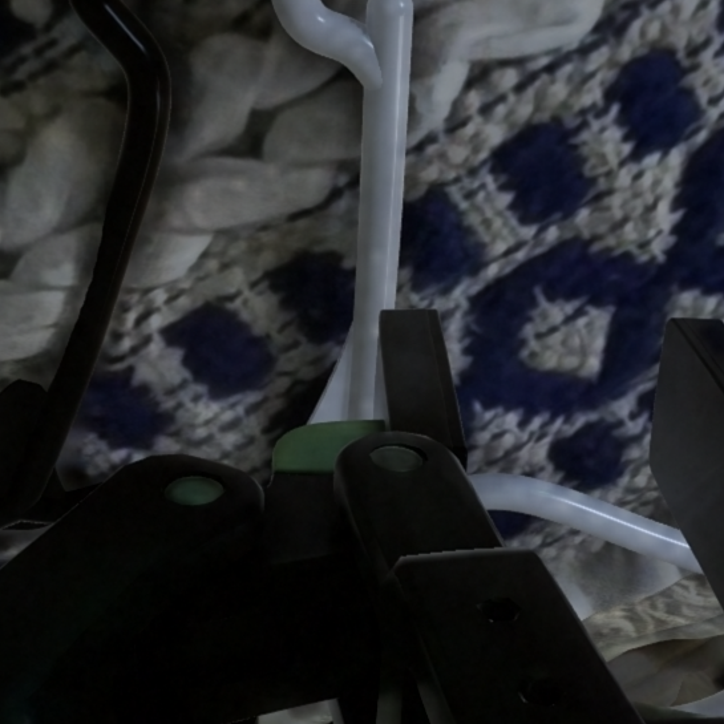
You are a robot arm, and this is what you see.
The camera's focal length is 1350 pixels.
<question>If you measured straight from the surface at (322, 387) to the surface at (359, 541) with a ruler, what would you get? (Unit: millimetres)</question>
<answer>about 132 millimetres</answer>
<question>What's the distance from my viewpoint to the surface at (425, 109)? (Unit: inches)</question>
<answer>about 8.3 inches</answer>
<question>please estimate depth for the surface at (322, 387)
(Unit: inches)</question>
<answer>about 9.6 inches</answer>
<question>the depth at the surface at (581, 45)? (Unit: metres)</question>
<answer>about 0.210 metres</answer>
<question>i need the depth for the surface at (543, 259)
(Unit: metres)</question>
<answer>about 0.235 metres</answer>
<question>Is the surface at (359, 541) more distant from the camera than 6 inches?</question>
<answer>no</answer>
